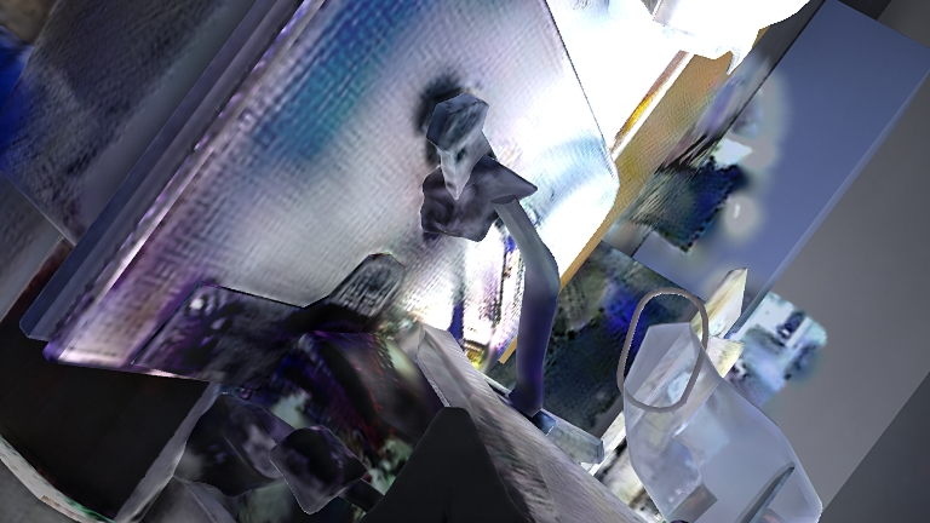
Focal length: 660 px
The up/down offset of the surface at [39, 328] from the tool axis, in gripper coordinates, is 11 mm up.
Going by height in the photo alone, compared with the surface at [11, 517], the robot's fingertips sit higher.
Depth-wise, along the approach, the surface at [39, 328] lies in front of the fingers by 16 mm.
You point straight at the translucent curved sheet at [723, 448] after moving 170 mm right and 232 mm down.
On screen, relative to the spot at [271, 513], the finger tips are higher.
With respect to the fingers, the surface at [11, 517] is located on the left.
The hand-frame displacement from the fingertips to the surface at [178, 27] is 67 mm left, 57 mm up and 75 mm forward.
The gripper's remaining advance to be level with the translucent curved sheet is 245 mm.
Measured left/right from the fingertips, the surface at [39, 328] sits 79 mm left.
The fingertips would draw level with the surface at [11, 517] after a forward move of 22 mm.
